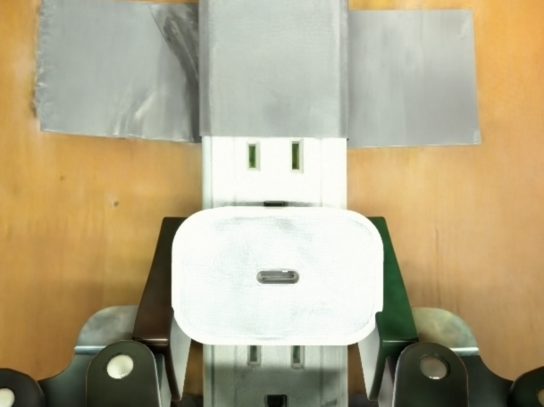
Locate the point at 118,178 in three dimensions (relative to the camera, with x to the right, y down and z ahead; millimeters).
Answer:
(-53, -9, 182)

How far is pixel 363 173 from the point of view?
0.600 feet

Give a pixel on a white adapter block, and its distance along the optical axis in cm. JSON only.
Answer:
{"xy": [245, 278], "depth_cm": 10.5}

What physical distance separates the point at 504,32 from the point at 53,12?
0.15 m

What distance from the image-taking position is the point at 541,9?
7.23 inches

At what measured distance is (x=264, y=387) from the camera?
15.5 centimetres

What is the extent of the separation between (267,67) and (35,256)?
10.2 centimetres

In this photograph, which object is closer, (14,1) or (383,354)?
(383,354)

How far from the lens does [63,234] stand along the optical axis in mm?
182

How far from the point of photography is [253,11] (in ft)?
0.50

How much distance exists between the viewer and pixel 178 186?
182 millimetres

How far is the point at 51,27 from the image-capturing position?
0.18 metres

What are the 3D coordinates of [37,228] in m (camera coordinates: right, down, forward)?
(-0.080, 0.008, 0.182)

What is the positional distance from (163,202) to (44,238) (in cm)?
4.3

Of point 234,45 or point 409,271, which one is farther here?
point 409,271

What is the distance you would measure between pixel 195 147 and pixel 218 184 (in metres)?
0.03

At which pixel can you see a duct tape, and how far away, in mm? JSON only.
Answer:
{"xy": [355, 76], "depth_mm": 182}

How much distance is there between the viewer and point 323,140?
6.11 inches

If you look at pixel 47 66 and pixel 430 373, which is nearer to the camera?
pixel 430 373
